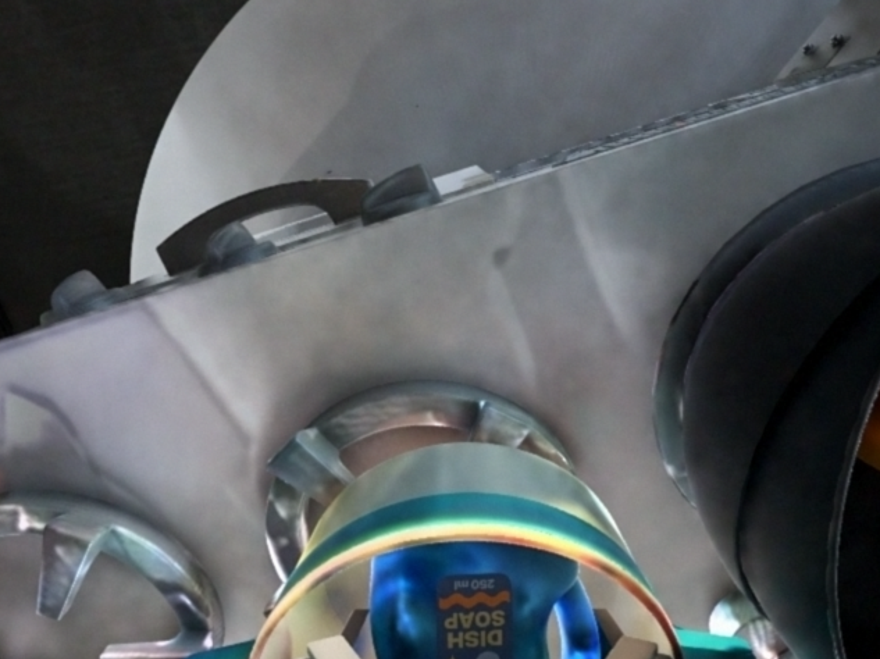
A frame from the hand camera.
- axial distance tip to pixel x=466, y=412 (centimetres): 0.7
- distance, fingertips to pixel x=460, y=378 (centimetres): 9.0
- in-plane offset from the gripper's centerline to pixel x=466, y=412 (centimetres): 0.5 to the left, 7.7 up
